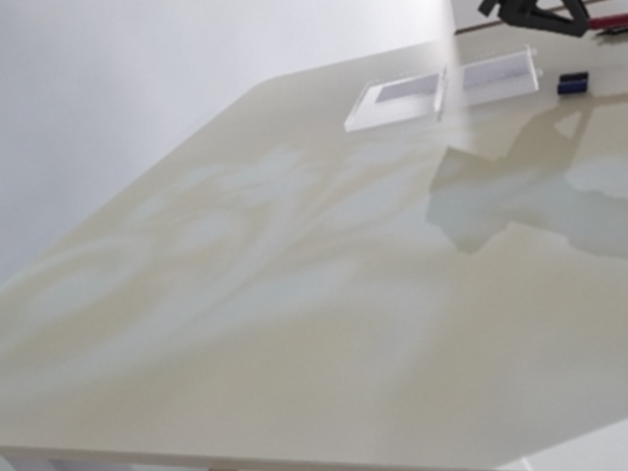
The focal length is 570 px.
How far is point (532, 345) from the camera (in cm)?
27.9
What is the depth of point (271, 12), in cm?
158.7
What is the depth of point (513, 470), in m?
0.225
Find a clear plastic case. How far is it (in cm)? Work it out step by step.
Pixel: (451, 77)
Edges: (354, 107), (533, 67)
Size in the image = sqrt((533 - 354)^2 + (107 - 67)^2) = 183 px
True size ≈ 21.4 cm
Distance from the camera = focal length * true size / size in the image = 570 * 21.4 / 183 = 66.7 cm
